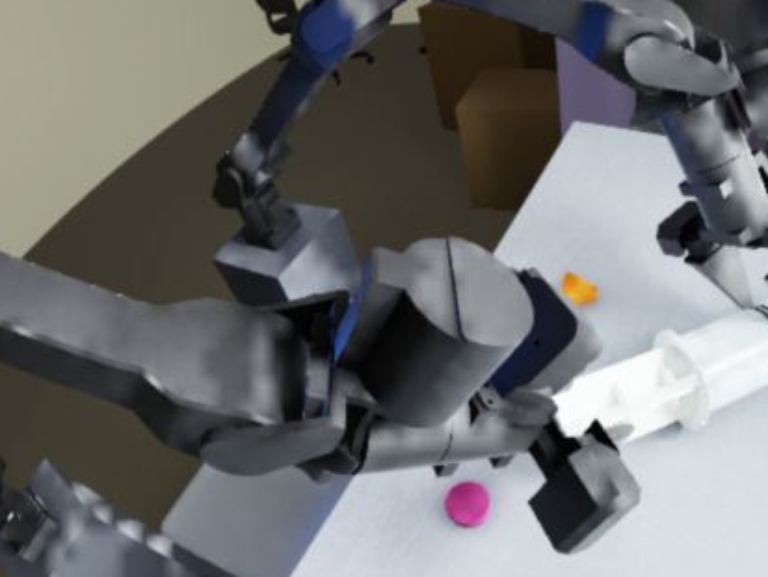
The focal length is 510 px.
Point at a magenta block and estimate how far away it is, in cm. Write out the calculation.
Position in the image: (462, 503)
Endpoints: (444, 505), (490, 505)
Apparent size = 490 - 444 = 46 px
Physical size: about 3.5 cm
Distance from the camera = focal length * physical size / apparent size = 510 * 3.5 / 46 = 38.8 cm
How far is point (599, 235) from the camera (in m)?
0.55
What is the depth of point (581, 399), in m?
0.37
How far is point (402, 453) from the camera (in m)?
0.24
